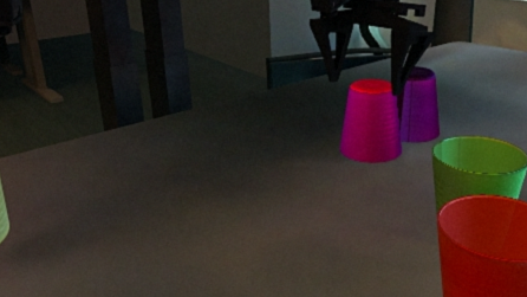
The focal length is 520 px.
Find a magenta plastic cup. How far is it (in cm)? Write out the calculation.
Position in the image: (368, 124)
Opposite edges: (371, 79), (371, 162)
Size in the image = 162 - 79 = 83 px
Real size: about 9.9 cm
Depth = focal length * real size / size in the image = 520 * 9.9 / 83 = 62.0 cm
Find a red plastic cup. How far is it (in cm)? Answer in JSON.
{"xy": [501, 276], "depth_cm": 29.2}
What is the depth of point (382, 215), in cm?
49.1
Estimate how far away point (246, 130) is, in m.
0.700
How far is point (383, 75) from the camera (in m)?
0.953
